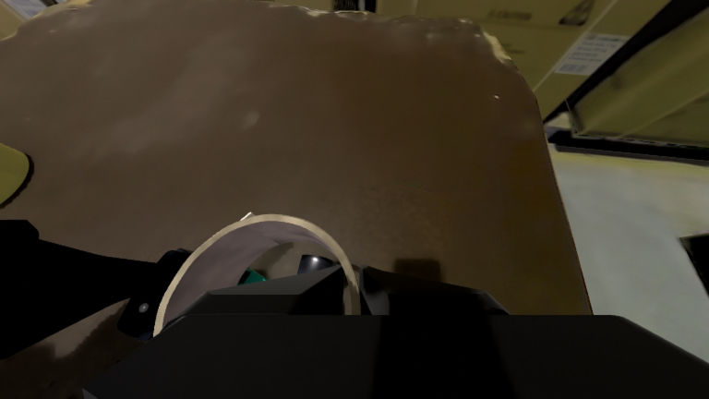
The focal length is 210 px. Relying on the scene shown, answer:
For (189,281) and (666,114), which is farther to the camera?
(666,114)

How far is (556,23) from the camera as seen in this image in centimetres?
65.2

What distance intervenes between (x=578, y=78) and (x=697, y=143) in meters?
0.81

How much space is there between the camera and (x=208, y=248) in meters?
0.10

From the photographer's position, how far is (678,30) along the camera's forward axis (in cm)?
71.0

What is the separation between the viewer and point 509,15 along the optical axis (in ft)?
2.13

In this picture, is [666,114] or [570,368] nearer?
[570,368]

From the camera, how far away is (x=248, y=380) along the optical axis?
0.92 inches

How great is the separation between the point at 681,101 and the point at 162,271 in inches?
62.27

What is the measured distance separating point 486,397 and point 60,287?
16.2 centimetres

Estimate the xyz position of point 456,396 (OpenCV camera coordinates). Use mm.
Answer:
(11, 21, 22)

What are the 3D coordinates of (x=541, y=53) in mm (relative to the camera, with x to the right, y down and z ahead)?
(646, -506, 726)

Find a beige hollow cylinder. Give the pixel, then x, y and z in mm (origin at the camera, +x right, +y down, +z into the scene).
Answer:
(242, 235), at (-58, 19, 109)

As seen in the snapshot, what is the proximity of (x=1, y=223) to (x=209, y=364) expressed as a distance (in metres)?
0.20

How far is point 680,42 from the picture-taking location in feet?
2.30

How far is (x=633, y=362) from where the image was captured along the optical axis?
23mm

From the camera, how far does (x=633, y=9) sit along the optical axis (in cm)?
60.4

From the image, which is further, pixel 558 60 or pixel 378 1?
pixel 558 60
